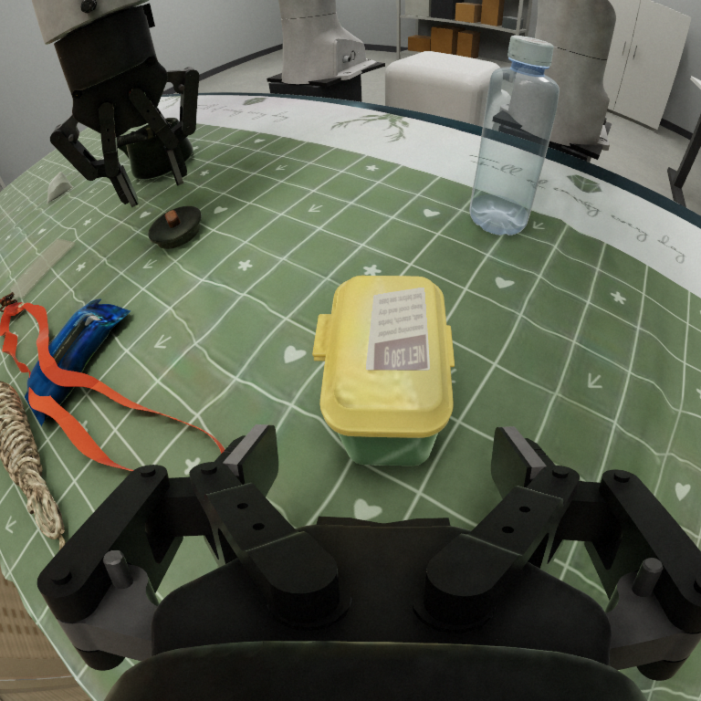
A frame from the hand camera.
In the wrist camera view, aligning the jaws with the blue packet at (x=68, y=342) takes a move of 25.1 centimetres to the left and 2.7 centimetres up.
Depth-wise, along the approach, the clear plastic bottle at (x=525, y=117) lies in front of the fingers by 11.6 centimetres.
From the hand's current position, the dark pot lid at (x=165, y=236) is to the left.
With the gripper as reference, the orange lanyard at (x=46, y=361) sits to the left.
